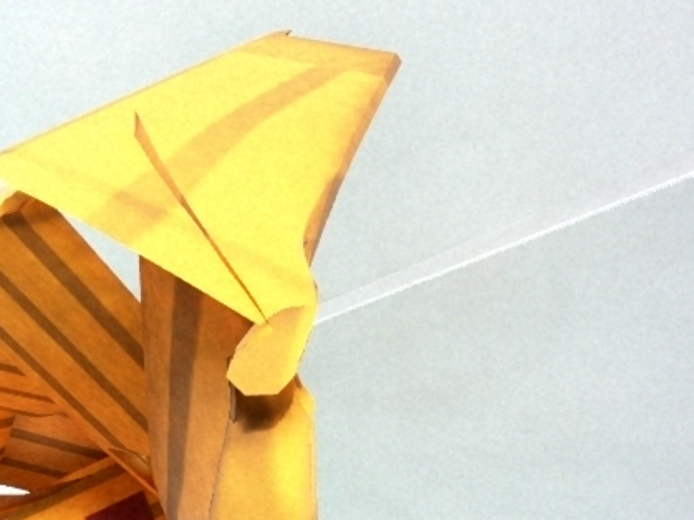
The scene depth at the point at (240, 371) is 3.7 inches.
From where the picture was taken, the point at (88, 204) is about 4.6 inches away.
In this image, the depth of the point at (237, 517) is roughly 3.5 inches.
Between the point at (174, 182) and the point at (237, 517), the distance is 2.0 inches.
The image puts the point at (176, 159) at a depth of 5.0 inches.
The image puts the point at (174, 182) at a depth of 4.7 inches.
The point at (254, 199) has a depth from the camera of 4.7 inches.
